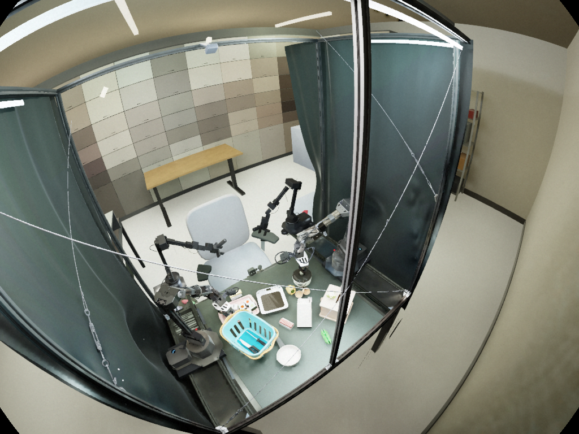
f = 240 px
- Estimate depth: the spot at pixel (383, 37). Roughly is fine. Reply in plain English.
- Measured from the camera, the spot at pixel (383, 37) is 0.72 meters away.
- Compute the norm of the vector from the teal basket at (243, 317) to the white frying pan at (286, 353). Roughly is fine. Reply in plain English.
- Straight-line distance, the teal basket at (243, 317) to the white frying pan at (286, 353): 0.28 meters.
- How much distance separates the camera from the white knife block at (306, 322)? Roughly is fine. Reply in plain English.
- The white knife block at (306, 322) sits 1.12 meters from the camera.
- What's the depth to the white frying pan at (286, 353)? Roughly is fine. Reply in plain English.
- The white frying pan at (286, 353) lies at roughly 1.03 meters from the camera.
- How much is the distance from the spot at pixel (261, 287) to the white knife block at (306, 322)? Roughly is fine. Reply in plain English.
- distance from the spot at pixel (261, 287) to the white knife block at (306, 322) is roughly 0.38 meters
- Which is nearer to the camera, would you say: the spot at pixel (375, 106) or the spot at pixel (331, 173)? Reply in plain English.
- Between the spot at pixel (375, 106) and the spot at pixel (331, 173), the one more in the foreground is the spot at pixel (375, 106).
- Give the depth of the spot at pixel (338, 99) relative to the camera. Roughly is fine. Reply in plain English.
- In this image, the depth of the spot at pixel (338, 99) is roughly 1.10 meters.
